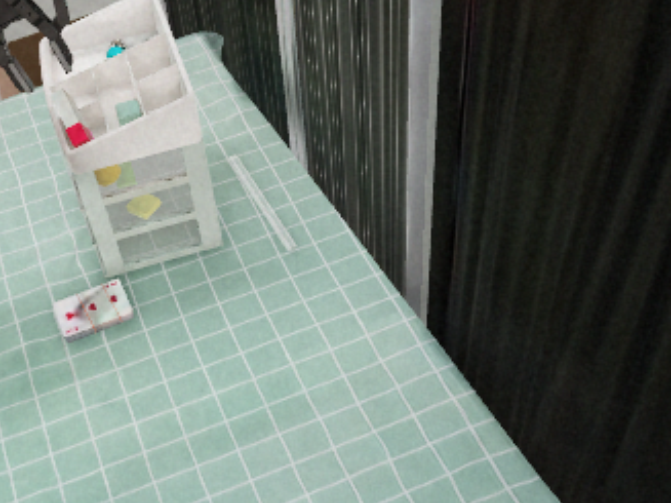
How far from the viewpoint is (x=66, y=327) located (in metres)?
1.078

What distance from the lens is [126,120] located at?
40.10 inches

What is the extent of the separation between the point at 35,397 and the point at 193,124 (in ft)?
1.152

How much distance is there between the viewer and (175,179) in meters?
1.061

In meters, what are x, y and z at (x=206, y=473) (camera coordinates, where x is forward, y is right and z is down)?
(0.968, -0.134, 0.230)

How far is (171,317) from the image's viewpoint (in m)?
1.100

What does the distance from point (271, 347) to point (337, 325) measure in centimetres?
8.0

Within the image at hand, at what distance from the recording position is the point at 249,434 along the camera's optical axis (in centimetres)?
99.7

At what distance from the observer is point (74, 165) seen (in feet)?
3.260

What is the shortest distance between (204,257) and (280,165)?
0.590 feet

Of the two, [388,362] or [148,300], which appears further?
[148,300]

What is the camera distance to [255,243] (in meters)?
1.169

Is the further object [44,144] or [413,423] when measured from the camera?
[44,144]

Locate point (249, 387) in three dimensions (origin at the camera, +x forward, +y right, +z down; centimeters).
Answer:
(103.5, -9.5, 14.9)

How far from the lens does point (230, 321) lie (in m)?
1.094

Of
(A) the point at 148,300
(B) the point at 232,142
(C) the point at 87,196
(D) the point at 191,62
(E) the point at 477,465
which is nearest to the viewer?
(E) the point at 477,465

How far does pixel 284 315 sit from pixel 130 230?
206mm

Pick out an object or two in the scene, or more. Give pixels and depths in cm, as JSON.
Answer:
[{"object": "clear plastic rod", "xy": [269, 212], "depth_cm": 119.2}]
